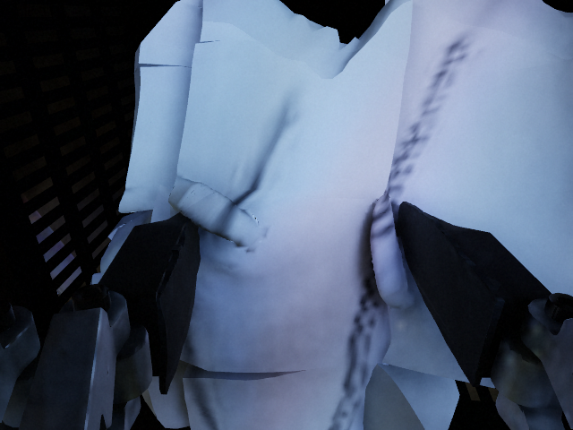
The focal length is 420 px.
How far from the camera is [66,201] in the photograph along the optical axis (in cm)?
21.8

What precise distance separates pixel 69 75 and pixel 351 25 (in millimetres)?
171

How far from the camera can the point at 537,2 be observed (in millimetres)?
154

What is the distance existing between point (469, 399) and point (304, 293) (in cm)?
16.0

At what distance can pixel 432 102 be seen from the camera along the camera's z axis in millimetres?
144

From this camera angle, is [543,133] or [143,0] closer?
[543,133]

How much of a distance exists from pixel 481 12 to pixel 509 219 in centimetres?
7.9

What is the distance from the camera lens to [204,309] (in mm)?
126

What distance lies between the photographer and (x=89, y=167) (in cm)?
23.3

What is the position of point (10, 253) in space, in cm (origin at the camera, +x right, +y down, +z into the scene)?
(-12.3, 1.7, 18.6)

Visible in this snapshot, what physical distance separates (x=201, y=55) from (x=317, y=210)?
0.192ft

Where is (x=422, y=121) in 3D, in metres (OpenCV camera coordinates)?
(0.046, -0.032, 0.142)

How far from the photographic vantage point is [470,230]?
9.8 cm

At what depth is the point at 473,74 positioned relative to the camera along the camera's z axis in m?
0.147

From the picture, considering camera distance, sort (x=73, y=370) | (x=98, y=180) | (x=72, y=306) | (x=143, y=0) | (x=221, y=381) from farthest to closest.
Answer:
(x=143, y=0), (x=98, y=180), (x=221, y=381), (x=72, y=306), (x=73, y=370)

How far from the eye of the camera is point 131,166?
14.0 cm
